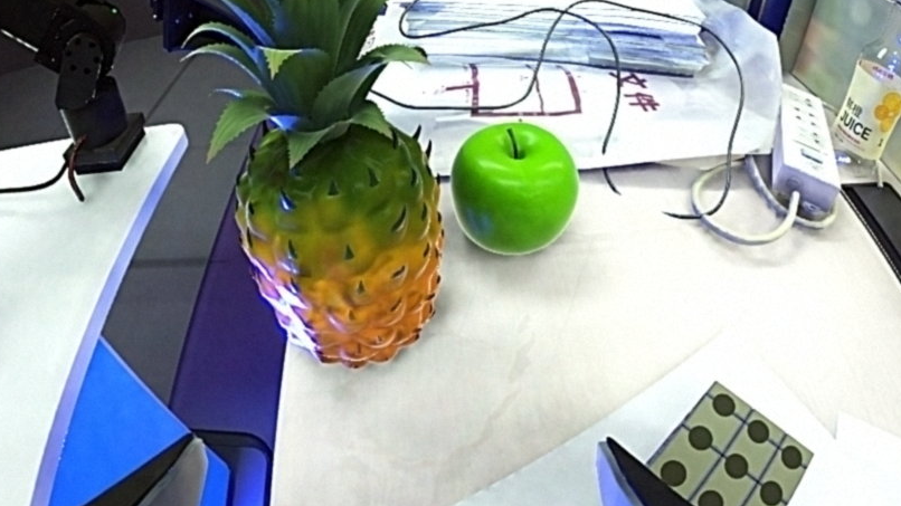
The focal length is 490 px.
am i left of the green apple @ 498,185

yes

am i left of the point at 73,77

no

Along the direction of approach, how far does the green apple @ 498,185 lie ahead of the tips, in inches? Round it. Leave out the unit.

7

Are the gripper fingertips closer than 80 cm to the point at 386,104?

yes

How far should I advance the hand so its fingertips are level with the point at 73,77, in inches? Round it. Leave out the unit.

11

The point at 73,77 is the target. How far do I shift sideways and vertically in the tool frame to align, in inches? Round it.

11 to the left / 4 up

